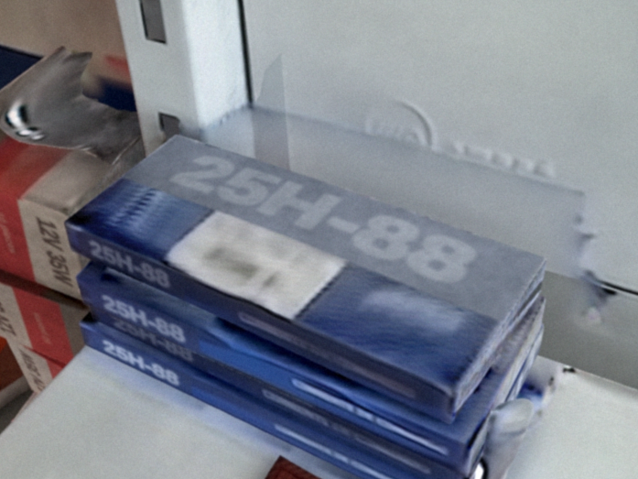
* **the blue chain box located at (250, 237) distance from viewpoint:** 235 millimetres
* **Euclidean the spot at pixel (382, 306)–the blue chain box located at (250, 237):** 46 millimetres
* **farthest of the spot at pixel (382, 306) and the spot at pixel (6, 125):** The spot at pixel (6, 125)
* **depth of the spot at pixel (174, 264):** 228 millimetres
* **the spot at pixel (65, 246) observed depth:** 319 millimetres
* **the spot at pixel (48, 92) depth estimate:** 288 millimetres
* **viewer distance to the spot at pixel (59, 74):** 293 millimetres
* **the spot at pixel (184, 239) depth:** 236 millimetres
